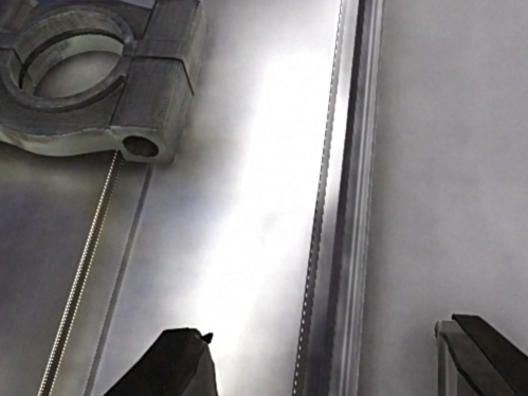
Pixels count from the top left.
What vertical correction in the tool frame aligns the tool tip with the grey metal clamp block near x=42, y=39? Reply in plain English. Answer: The vertical component of the grey metal clamp block near x=42, y=39's offset from the gripper axis, in the wrist image, is 0.039 m up.
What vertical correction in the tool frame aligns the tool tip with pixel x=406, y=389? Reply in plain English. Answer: The vertical component of pixel x=406, y=389's offset from the gripper axis, in the wrist image, is 0.012 m down.
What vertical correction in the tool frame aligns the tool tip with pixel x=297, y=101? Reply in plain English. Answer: The vertical component of pixel x=297, y=101's offset from the gripper axis, in the wrist image, is 0.027 m up.
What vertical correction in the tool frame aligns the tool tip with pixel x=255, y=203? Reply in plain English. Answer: The vertical component of pixel x=255, y=203's offset from the gripper axis, in the wrist image, is 0.011 m up.
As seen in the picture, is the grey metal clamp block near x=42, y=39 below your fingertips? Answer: No.
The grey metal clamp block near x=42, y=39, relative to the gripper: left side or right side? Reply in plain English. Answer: The grey metal clamp block near x=42, y=39 lies to the gripper's left.
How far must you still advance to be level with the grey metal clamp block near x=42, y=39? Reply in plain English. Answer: Counting only the direction the gripper points, the grey metal clamp block near x=42, y=39 is ahead of the jaw tips by 0.072 m.
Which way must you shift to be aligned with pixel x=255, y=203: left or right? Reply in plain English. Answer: To bring the tool in line with pixel x=255, y=203, nudge it left.
